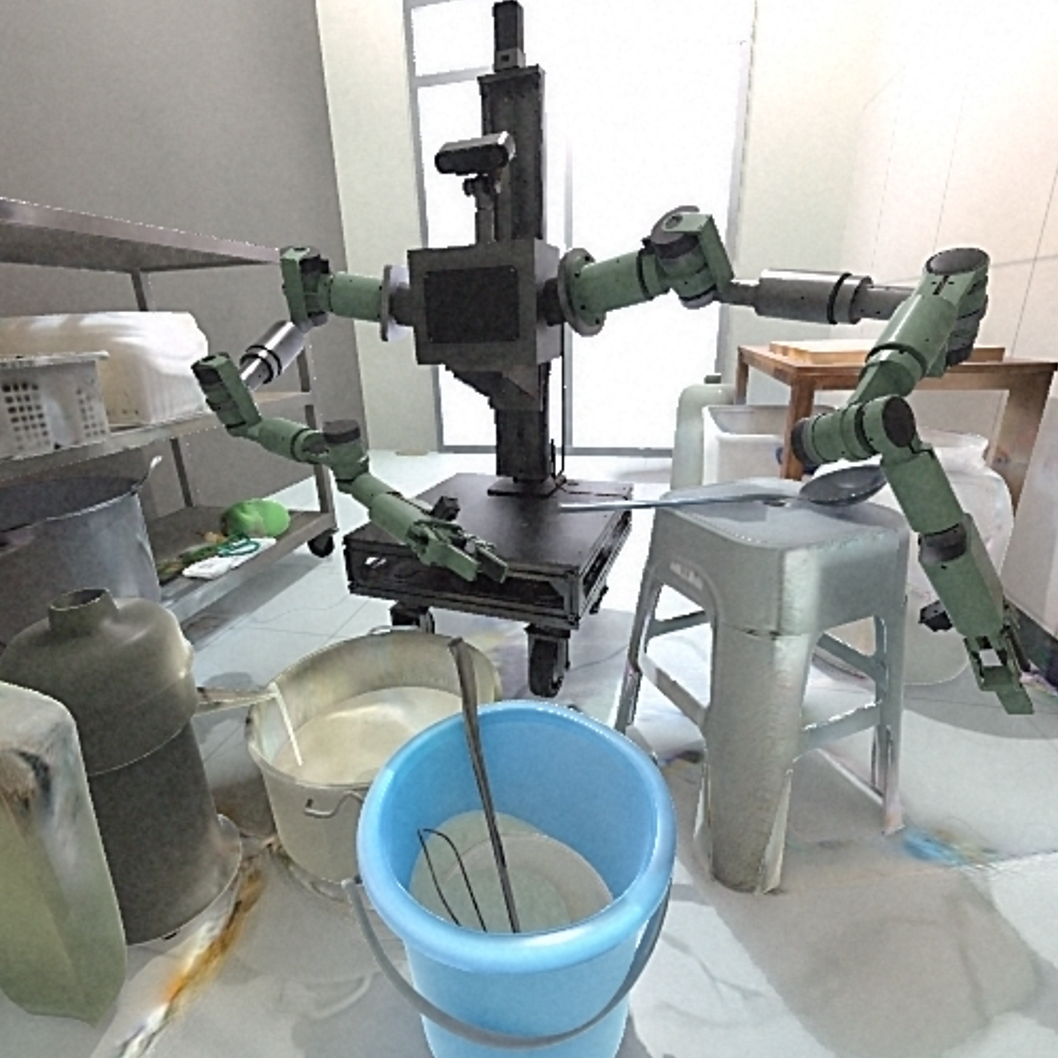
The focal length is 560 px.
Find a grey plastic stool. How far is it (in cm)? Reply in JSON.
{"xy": [768, 550], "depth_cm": 72.3}
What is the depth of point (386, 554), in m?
1.195
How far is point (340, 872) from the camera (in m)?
0.834
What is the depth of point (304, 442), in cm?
90.4
